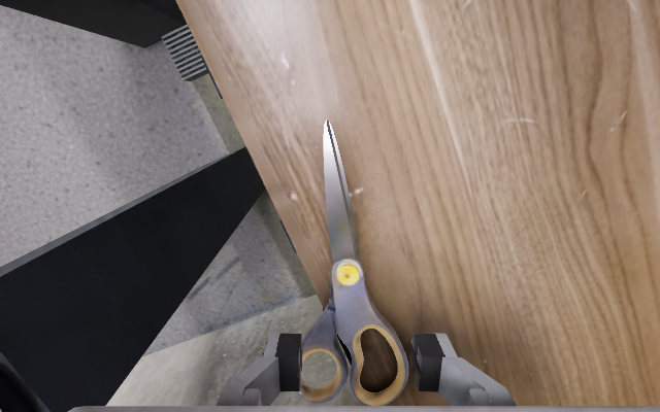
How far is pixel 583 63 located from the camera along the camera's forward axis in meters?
0.19

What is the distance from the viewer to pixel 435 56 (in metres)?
0.19

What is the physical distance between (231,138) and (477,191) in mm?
952

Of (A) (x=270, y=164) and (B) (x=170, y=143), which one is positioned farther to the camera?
(B) (x=170, y=143)

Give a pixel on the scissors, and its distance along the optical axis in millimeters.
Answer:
(350, 307), 221 millimeters

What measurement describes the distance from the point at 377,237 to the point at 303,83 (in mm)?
103

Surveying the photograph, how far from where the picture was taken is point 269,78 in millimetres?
192

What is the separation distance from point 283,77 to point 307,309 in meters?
1.04

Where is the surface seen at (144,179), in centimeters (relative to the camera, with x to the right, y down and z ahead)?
(-58.6, -8.3, 109.2)

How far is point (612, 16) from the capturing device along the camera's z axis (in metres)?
0.18

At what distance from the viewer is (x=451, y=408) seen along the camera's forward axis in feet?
0.35

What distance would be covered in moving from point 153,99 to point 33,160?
0.44 metres

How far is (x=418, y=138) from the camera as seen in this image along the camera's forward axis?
202mm

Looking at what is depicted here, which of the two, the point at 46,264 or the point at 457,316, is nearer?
the point at 457,316

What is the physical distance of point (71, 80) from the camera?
1.01m

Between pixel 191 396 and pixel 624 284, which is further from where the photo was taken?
pixel 191 396

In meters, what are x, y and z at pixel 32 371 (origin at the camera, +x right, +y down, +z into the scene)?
(-0.225, 0.125, 0.260)

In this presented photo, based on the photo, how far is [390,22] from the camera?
18.4 centimetres
